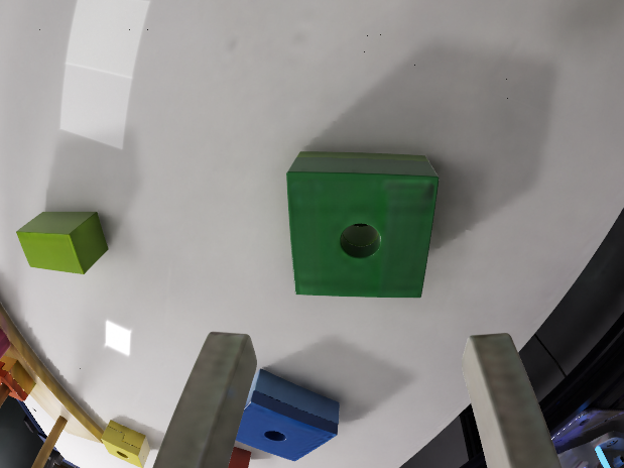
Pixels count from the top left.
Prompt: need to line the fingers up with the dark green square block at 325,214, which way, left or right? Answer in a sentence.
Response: With the gripper as reference, the dark green square block at 325,214 sits to the left.

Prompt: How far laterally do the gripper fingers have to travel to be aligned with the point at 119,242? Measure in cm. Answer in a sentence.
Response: Centering the tool tip on the point at 119,242 calls for a sideways translation of 15.1 cm left.

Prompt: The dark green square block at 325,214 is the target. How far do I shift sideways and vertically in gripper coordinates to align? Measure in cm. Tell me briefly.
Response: It's 1.4 cm left and 3.6 cm up.

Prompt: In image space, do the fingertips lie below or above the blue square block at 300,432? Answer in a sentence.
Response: In the picture, the fingertips are above the blue square block at 300,432.

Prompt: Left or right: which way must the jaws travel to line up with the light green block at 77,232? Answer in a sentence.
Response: To center on the light green block at 77,232, the arm must translate left.

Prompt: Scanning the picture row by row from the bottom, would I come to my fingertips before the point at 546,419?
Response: No.

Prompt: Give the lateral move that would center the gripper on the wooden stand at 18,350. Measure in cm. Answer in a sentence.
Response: In the left-right direction, the wooden stand at 18,350 is displaced from the claw by 35.9 cm left.

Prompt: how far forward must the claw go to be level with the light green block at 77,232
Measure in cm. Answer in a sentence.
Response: Only counting the approach direction, the light green block at 77,232 is forward of the fingertip plane by 4.6 cm.

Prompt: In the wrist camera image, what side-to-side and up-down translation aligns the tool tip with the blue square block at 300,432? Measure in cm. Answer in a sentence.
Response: The alignment correction needed for the blue square block at 300,432 in the end effector's frame is 4.4 cm left and 13.7 cm down.

